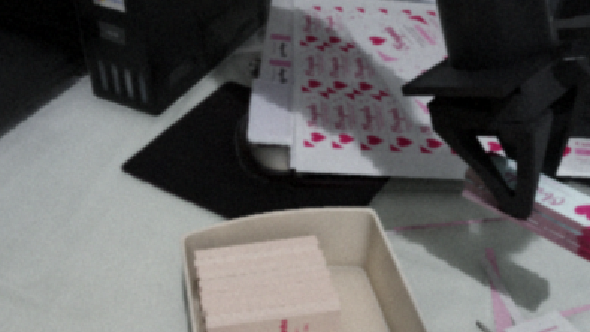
Tell me the distance from the camera to the spot at pixel (x=130, y=56). Answer in a sentence.
The z-distance from the camera to the spot at pixel (x=130, y=56) is 68.7 centimeters.
From the camera's point of view, is the spot at pixel (x=293, y=184) or the spot at pixel (x=112, y=298) farther away? Answer in a sentence.
Of the spot at pixel (x=112, y=298) and the spot at pixel (x=293, y=184), the more distant from the viewpoint is the spot at pixel (x=293, y=184).
What's the z-distance of the spot at pixel (x=218, y=168) from the camera? Answer in a sentence.
The spot at pixel (x=218, y=168) is at a depth of 65.5 centimeters.
I need the depth offset of the spot at pixel (x=48, y=229) relative to the spot at pixel (x=275, y=329), please. Answer in a sentence.
Depth-wise, the spot at pixel (x=48, y=229) exceeds the spot at pixel (x=275, y=329) by 13.3 centimeters.
